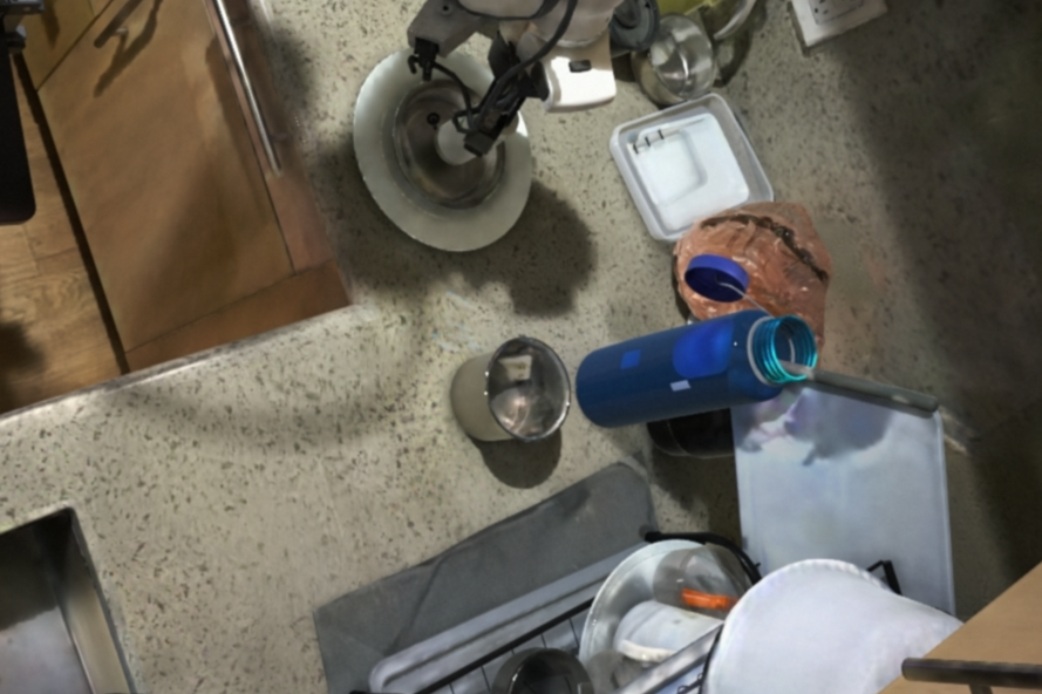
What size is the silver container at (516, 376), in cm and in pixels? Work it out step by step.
Physical size ≈ 12.3 cm
Edge pixels: (450, 389), (570, 389)
Size in the image = 570 - 450 = 120 px
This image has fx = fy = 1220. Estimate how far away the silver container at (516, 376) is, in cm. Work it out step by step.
Distance = focal length · physical size / size in the image = 1220 · 12.3 / 120 = 125.0 cm
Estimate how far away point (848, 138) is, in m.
1.452
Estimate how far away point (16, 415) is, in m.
1.017
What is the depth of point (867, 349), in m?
1.516
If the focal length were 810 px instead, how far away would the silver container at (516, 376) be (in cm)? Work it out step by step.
Distance = focal length · physical size / size in the image = 810 · 12.3 / 120 = 83.0 cm
